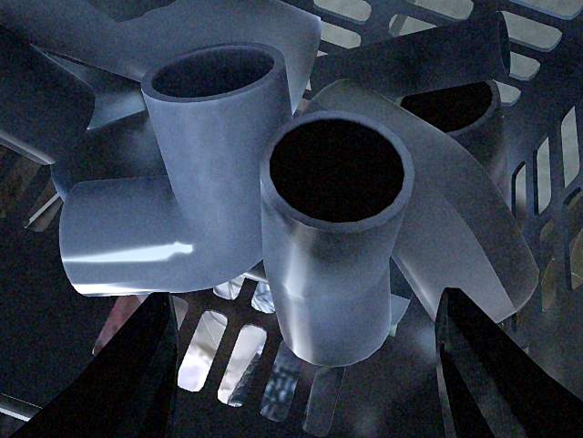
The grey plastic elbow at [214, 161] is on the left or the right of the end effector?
It's left for the grey plastic elbow at [214, 161].
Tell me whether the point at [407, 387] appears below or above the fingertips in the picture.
In the picture, the point at [407, 387] is below the fingertips.
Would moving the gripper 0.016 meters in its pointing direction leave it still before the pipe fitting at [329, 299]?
yes
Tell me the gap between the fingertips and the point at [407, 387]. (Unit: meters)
0.145 meters, roughly.
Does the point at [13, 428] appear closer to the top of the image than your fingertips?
No.
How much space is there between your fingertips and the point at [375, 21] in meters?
roughly 0.150 meters
